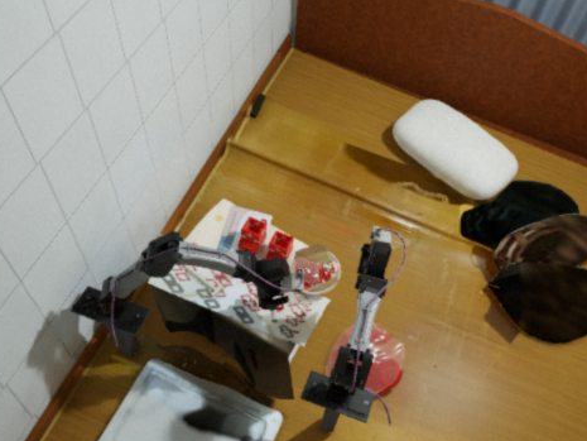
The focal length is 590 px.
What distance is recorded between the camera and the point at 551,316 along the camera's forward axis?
7.802 ft

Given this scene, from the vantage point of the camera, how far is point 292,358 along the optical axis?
2288 millimetres

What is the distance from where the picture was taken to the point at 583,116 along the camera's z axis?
2805 millimetres

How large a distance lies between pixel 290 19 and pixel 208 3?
40.53 inches

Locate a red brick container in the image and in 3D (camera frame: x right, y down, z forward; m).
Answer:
(251, 235), at (-0.142, 0.055, 2.118)

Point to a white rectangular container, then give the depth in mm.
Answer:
(166, 421), 2133 mm

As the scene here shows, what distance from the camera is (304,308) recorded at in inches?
80.80

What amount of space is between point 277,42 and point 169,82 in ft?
3.594

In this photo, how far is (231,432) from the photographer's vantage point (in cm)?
211.7

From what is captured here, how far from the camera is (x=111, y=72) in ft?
6.052

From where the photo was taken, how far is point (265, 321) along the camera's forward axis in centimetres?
202.4

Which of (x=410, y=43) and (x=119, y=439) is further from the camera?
(x=410, y=43)

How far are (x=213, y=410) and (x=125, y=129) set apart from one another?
3.366 ft

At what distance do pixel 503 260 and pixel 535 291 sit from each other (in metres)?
0.193

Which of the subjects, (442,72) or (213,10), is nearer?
(213,10)

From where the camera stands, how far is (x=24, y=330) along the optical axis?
1853mm

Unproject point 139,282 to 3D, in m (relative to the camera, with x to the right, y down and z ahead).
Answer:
(-0.455, 0.187, 1.829)

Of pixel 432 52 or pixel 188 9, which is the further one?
pixel 432 52

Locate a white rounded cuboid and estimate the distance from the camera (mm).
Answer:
(444,144), 2727 mm

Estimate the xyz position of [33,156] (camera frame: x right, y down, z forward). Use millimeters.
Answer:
(-669, -166, 1638)
